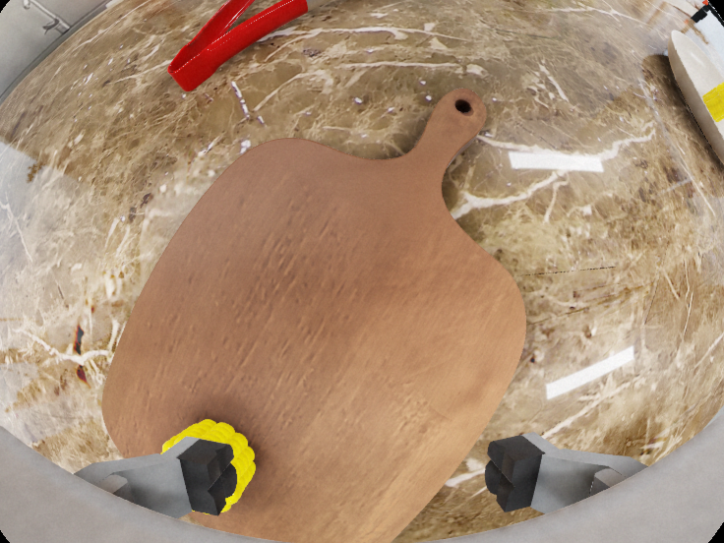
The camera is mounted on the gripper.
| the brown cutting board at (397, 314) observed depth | 14.8 centimeters |
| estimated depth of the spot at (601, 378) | 15.9 centimeters |
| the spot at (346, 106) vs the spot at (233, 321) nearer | The spot at (233, 321) |
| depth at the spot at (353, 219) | 15.3 centimeters |
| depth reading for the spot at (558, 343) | 16.3 centimeters |
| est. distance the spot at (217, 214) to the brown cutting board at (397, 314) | 11.1 centimeters |
